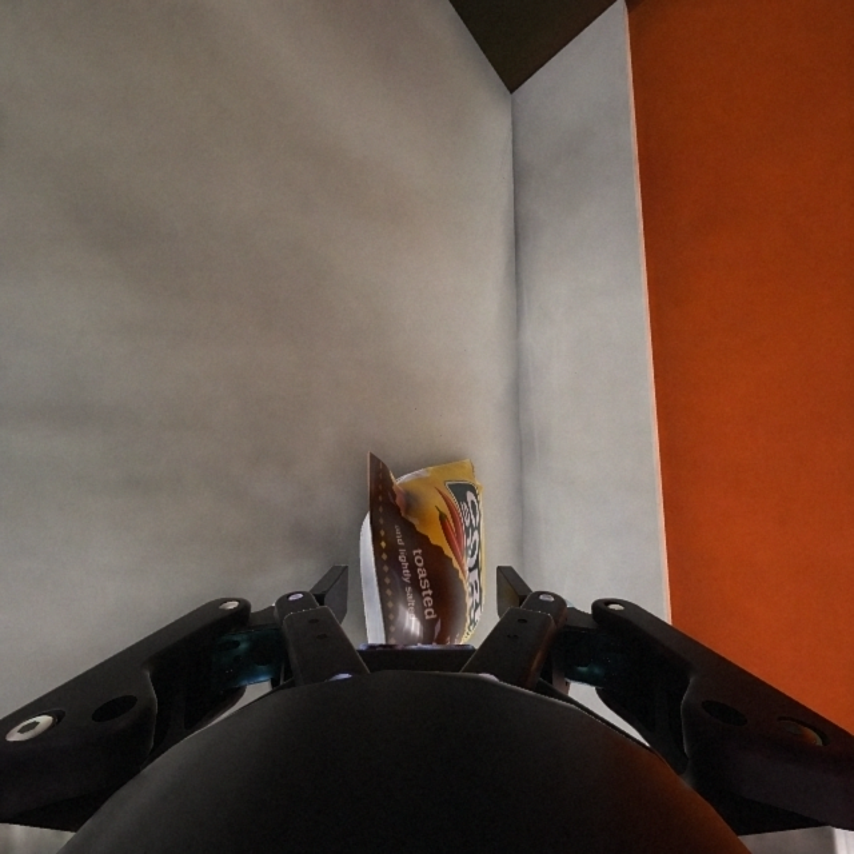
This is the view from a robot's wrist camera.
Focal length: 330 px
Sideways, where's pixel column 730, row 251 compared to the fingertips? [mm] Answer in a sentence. Measured left/right from the fingertips, pixel column 730, row 251 sits 207 mm to the right.
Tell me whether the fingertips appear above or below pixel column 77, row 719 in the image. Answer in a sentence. The fingertips appear above pixel column 77, row 719 in the image.
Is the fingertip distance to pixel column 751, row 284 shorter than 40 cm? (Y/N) Y
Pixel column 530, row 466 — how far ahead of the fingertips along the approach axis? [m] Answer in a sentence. Pixel column 530, row 466 lies ahead of the gripper tips, along the gripper axis, by 0.133 m.
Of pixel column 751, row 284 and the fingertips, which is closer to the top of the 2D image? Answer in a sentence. Pixel column 751, row 284 is nearer the top of the 2D image than the fingertips.
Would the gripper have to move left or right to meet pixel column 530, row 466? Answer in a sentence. Aligning the TCP with pixel column 530, row 466 requires a shift to the right.
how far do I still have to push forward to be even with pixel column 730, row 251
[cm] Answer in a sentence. Along the tool axis, pixel column 730, row 251 sits beyond the tool tip by 4.2 cm.
